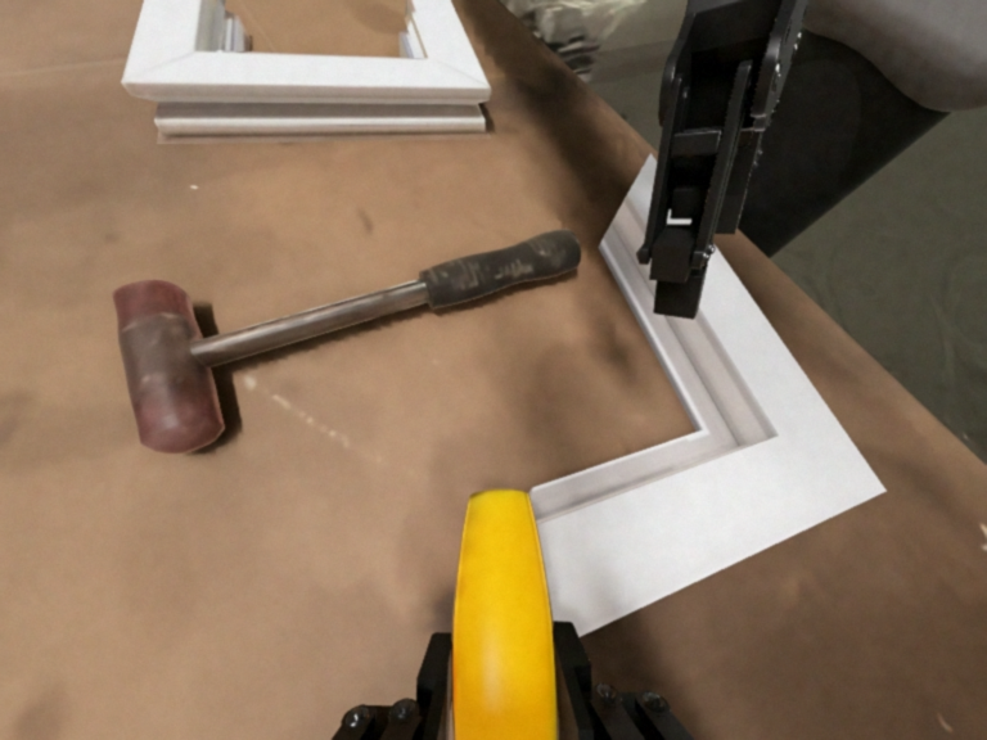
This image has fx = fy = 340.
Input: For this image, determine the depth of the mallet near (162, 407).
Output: ~153mm.
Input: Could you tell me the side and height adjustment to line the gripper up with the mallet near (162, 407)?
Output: 152mm left and 76mm up.
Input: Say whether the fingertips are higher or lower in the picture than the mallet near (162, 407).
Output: Lower.
